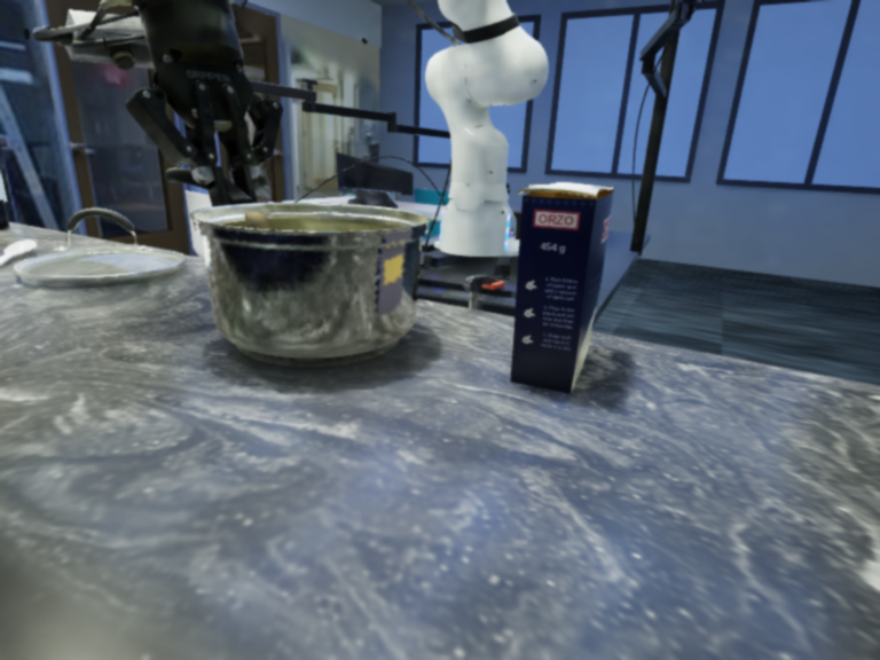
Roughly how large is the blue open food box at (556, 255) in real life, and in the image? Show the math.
True span ≈ 13.4 cm
Edges: (538, 387), (567, 182)
Span in pixels = √((567 − 538)² + (387 − 182)²) = 207 px
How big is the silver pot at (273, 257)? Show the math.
True span ≈ 15.0 cm
Edges: (205, 262), (416, 300)
Span in pixels = √((416 − 205)² + (300 − 262)²) = 214 px
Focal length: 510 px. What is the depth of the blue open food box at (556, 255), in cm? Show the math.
Depth = focal length × true span ÷ span in pixels = 510 × 13.4 ÷ 207 = 33.0 cm
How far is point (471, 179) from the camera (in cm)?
97.9
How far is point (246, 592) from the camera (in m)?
0.179
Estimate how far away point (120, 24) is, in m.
0.453
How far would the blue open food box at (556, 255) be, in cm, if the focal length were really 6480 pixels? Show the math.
Depth = focal length × true span ÷ span in pixels = 6480 × 13.4 ÷ 207 = 419.5 cm
